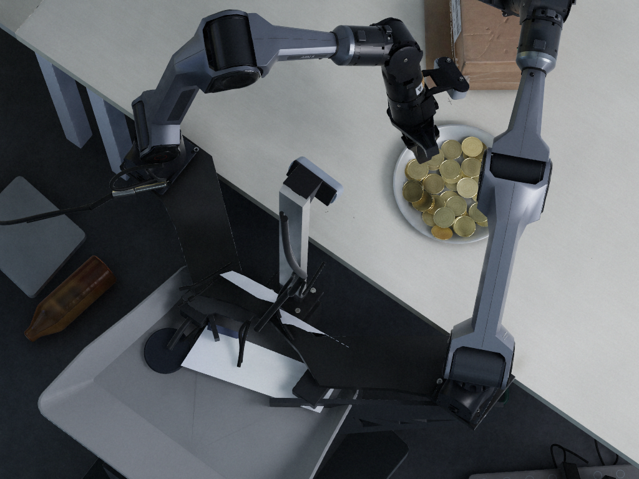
| camera range to the spot at [360, 135] | 2.8 m. |
| camera range to the silver metal plate near [420, 226] | 2.7 m. |
| camera range to the spot at [390, 153] | 2.8 m. |
| camera range to the brown bottle near [56, 321] | 3.4 m. |
| camera range to the spot at [457, 92] | 2.5 m. |
